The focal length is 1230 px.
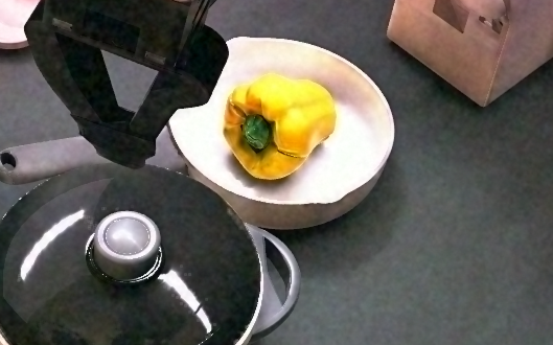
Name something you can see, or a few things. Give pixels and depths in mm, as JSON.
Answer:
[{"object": "yellow bell pepper", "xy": [277, 134], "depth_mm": 595}, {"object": "dark pot lid", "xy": [169, 283], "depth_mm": 495}]

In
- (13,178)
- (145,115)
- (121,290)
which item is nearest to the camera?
(145,115)

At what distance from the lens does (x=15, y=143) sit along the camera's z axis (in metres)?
0.625

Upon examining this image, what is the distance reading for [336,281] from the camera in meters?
0.591

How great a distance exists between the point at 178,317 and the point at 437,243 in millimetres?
176

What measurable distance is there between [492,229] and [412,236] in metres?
0.043

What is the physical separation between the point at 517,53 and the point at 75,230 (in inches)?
10.87

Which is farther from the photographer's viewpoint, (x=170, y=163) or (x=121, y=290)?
(x=170, y=163)

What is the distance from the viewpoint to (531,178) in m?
0.650

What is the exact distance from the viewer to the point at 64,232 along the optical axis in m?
0.505

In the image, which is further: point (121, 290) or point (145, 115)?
point (121, 290)

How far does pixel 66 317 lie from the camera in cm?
48.0

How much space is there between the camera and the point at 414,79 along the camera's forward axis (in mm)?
690

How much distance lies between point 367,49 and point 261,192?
130 mm

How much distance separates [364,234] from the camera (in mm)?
612

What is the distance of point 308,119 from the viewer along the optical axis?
1.971ft

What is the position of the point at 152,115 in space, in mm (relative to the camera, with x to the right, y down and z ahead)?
(-37, -17, 361)

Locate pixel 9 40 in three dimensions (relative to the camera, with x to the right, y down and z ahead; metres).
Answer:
(-0.143, -0.071, 0.657)
